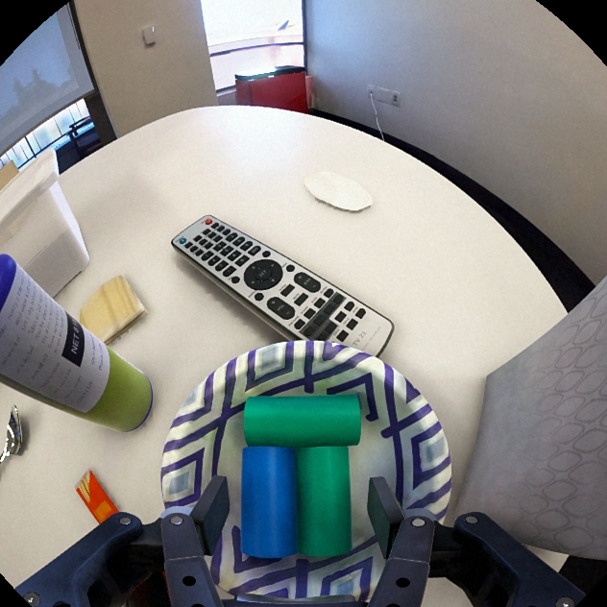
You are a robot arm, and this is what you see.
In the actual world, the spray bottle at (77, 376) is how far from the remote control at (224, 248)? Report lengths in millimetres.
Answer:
151 millimetres
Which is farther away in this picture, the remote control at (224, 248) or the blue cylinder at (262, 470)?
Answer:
the remote control
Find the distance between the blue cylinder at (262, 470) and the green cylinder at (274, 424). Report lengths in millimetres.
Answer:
24 millimetres
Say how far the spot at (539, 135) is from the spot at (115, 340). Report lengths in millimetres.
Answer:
1951 millimetres
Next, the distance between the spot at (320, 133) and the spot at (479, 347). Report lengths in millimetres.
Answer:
401 millimetres
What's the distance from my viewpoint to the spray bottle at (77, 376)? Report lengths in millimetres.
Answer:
97 millimetres
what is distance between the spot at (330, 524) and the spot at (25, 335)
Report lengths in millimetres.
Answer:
158 millimetres
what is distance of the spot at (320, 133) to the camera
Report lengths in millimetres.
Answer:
396 millimetres
